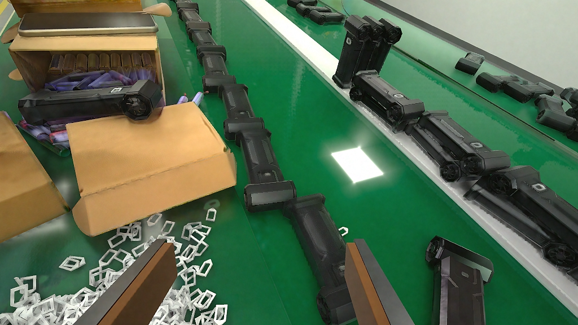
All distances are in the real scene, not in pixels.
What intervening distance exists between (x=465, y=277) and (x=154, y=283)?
36.1 centimetres

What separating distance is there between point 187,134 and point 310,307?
0.880 ft

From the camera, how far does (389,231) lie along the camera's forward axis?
392 mm

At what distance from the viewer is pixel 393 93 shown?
540 mm

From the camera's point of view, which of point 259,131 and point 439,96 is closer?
point 259,131

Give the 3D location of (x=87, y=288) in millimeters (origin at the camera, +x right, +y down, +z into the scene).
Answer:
(-192, 120, 253)

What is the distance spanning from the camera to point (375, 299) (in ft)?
0.236

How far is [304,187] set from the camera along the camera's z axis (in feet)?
1.405

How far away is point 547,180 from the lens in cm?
55.3

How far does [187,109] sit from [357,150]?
1.041 feet

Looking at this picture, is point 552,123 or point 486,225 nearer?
point 486,225

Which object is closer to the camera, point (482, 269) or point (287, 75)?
point (482, 269)

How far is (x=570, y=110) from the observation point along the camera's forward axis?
746 millimetres

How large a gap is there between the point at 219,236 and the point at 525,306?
39.9cm

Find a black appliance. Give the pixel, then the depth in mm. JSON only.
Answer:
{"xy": [337, 18], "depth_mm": 1134}

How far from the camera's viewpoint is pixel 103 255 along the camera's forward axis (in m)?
0.284

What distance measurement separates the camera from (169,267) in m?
0.095

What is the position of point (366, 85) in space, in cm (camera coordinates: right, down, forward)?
(16.7, -16.7, 57.6)
